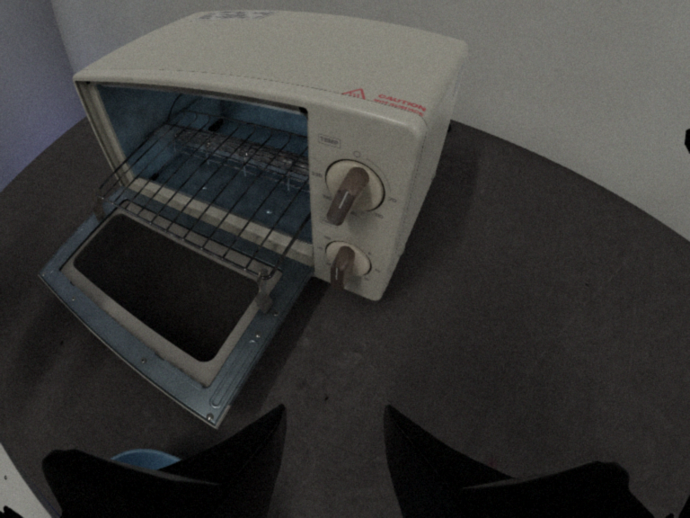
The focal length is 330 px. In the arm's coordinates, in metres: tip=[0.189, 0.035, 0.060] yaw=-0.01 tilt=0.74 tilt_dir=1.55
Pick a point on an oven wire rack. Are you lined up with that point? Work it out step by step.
Oven wire rack: at (242, 268)
Spot straight below the gripper: (335, 444)
Gap right in the image: about -0.076 m
Gap up in the image: about 0.120 m
Image right, in the arm's axes = (cos(yaw), sin(yaw)) = (cos(-0.01), sin(-0.01)) = (1.000, -0.010)
Image up, in the arm's axes = (-sin(yaw), cos(yaw)) = (0.010, 1.000)
Move = gap right * image right + gap up * image up = -0.076 * (1.000, -0.010) + 0.120 * (0.010, 1.000) = (-0.075, 0.121) m
Goal = tip + move = (0.189, 0.035) + (-0.075, 0.121) = (0.114, 0.156) m
Distance to move = sqrt((-0.075)^2 + 0.121^2) = 0.142 m
Lined up (within 0.02 m)? 0.142 >= 0.02, so no
